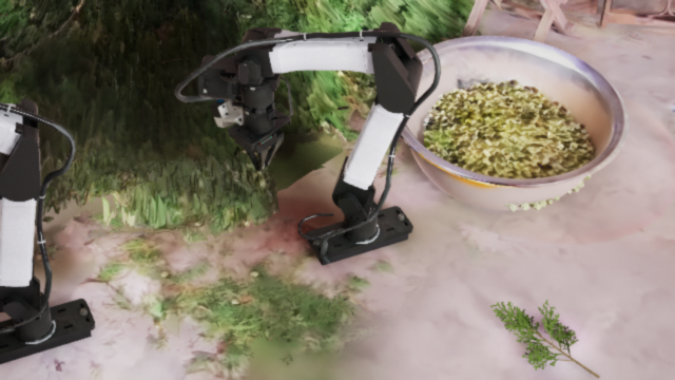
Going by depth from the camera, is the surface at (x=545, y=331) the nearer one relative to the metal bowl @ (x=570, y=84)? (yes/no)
yes
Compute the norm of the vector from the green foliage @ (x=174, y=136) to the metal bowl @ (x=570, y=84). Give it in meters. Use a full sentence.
The distance of the green foliage @ (x=174, y=136) from the metal bowl @ (x=570, y=84) is about 0.82 m.
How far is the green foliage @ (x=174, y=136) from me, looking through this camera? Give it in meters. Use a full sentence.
In camera coordinates, the green foliage @ (x=174, y=136) has a depth of 2.52 m.
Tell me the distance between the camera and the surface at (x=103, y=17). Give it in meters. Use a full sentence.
Seen from the camera, the surface at (x=103, y=17) lies at a depth of 2.43 m.
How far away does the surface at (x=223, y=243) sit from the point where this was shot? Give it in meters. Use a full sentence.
The surface at (x=223, y=243) appears at a camera distance of 2.35 m.
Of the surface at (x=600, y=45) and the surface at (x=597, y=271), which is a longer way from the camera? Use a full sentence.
Of the pair the surface at (x=600, y=45) and the surface at (x=597, y=271), the one farther out is the surface at (x=600, y=45).
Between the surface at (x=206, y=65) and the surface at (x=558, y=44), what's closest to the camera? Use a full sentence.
Between the surface at (x=206, y=65) and the surface at (x=558, y=44), the one that comes first in depth is the surface at (x=206, y=65).
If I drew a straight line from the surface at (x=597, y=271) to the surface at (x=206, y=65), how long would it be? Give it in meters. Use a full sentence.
The vector from the surface at (x=597, y=271) to the surface at (x=206, y=65) has a length of 0.84 m.
